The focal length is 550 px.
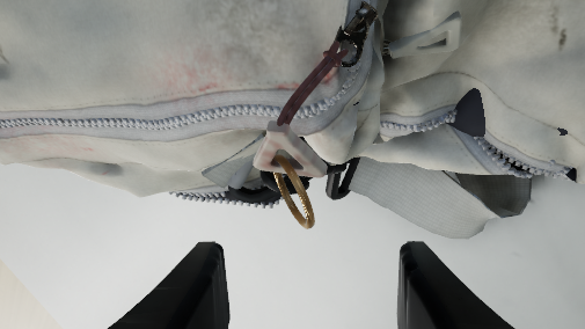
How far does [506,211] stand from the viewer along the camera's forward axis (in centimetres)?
24.2

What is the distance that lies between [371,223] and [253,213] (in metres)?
0.10

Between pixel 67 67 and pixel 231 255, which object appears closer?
pixel 67 67

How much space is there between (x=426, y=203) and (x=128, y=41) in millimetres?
154

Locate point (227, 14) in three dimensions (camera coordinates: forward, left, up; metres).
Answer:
(0.174, 0.021, 0.048)

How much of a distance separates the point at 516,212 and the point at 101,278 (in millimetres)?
502

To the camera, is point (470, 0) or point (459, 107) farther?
point (459, 107)

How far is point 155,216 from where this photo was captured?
47.1cm

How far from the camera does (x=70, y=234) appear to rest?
1.990 feet

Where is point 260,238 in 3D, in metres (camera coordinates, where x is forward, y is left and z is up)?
(0.396, 0.023, -0.053)

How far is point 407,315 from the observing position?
4.22 inches

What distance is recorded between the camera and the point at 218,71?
0.608 ft

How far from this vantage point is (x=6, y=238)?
747 millimetres

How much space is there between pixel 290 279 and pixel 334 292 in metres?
0.04

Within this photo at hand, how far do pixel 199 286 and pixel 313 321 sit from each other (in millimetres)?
326

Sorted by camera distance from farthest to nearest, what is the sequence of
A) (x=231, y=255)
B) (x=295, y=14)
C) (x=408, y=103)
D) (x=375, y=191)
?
(x=231, y=255)
(x=375, y=191)
(x=408, y=103)
(x=295, y=14)

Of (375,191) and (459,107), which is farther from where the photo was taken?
(375,191)

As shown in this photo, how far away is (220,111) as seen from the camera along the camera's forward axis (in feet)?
0.65

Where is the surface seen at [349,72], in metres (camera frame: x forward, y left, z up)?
(0.175, -0.018, 0.030)

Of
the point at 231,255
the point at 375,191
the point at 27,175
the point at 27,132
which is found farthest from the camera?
the point at 27,175

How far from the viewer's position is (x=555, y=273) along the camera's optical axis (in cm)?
26.3

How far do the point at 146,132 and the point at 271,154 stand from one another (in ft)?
0.27

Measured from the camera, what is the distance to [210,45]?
182mm
